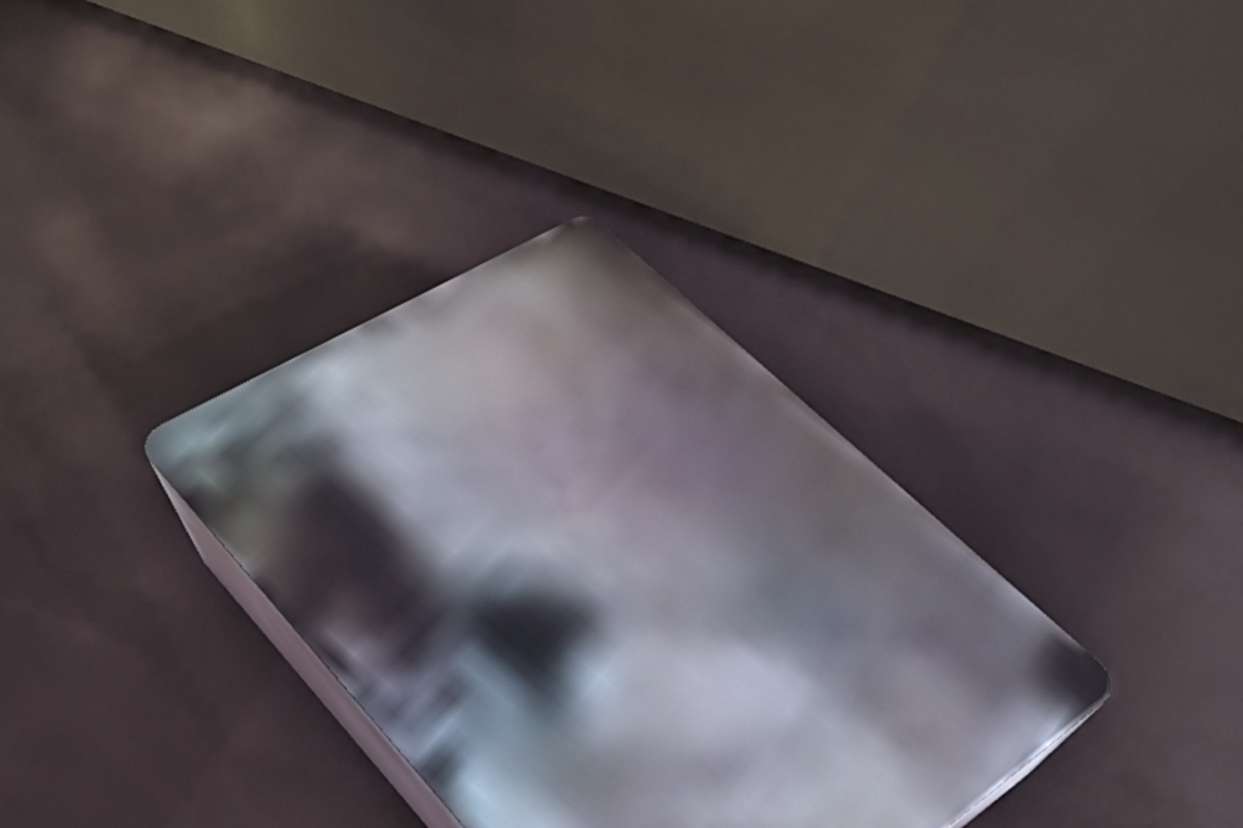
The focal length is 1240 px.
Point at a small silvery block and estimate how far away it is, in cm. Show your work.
Location: (501, 639)
Opposite edges: (384, 776), (814, 412)
Apparent span = sqrt((814 - 384)**2 + (776 - 412)**2) = 563 px
True span ~ 7.3 cm
Depth = focal length * true span / apparent span = 1240 * 7.3 / 563 = 16.1 cm
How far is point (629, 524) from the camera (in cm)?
16.0
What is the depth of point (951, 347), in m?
0.210
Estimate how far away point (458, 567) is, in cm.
15.6
